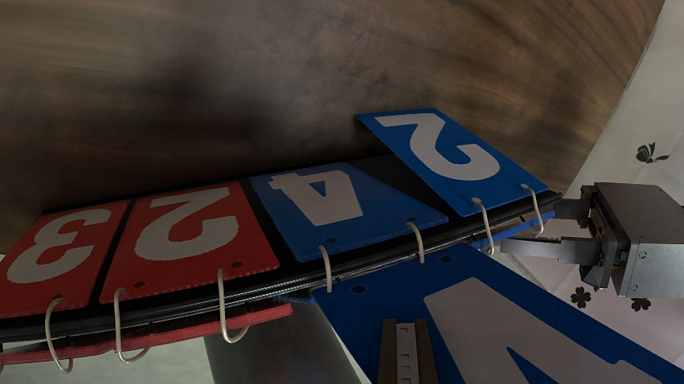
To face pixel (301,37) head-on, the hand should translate 2.6in to the left and 3.5in up.
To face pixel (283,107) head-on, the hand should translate 3.3in to the left and 1.5in up.
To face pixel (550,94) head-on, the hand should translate 7.7in to the right and 1.3in up.
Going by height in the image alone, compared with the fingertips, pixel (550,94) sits higher.
